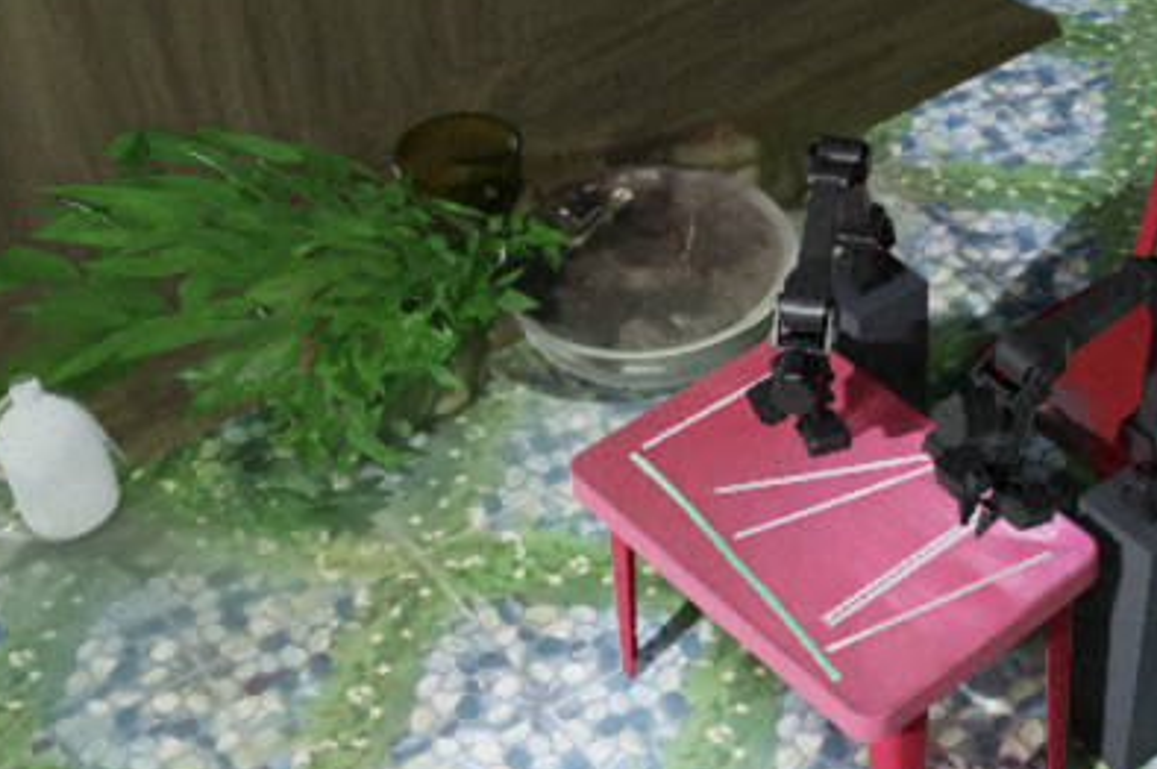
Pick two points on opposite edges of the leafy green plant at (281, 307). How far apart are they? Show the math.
Physical size ≈ 45.9 cm
Opposite edges: (263, 410), (311, 146)
Size in pixels = √((311 − 263)² + (410 − 146)²) = 268 px
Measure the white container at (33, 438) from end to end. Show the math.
Physical size ≈ 29.4 cm
Opposite edges: (20, 376), (84, 531)
Size in pixels = √((84 − 20)² + (531 − 376)²) = 168 px
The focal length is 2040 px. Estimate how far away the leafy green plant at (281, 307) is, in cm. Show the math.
Depth = focal length × physical size / size in pixels = 2040 × 45.9 / 268 = 349.4 cm
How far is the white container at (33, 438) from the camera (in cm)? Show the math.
Depth = focal length × physical size / size in pixels = 2040 × 29.4 / 168 = 357.0 cm
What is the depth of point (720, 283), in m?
3.69
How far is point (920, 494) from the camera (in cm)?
278.4
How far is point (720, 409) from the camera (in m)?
2.92
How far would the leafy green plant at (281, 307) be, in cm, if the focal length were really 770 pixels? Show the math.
Depth = focal length × physical size / size in pixels = 770 × 45.9 / 268 = 131.9 cm
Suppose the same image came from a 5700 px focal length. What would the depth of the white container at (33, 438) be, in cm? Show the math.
Depth = focal length × physical size / size in pixels = 5700 × 29.4 / 168 = 997.5 cm
